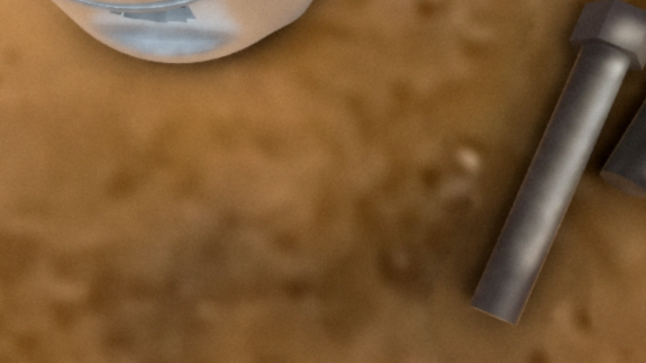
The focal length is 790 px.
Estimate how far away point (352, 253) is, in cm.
13.8
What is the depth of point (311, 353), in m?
0.14
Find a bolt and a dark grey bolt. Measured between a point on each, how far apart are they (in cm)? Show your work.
Bolt: pixel (601, 44), depth ≈ 12.8 cm
Dark grey bolt: pixel (639, 154), depth ≈ 12.6 cm
Gap across the image ≈ 1.9 cm
Depth gap = 12.8 − 12.6 = 0.2 cm
Distance = √(gap across the image² + depth gap²) = √(1.9² + 0.2²) = 1.9 cm
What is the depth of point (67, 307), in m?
0.14
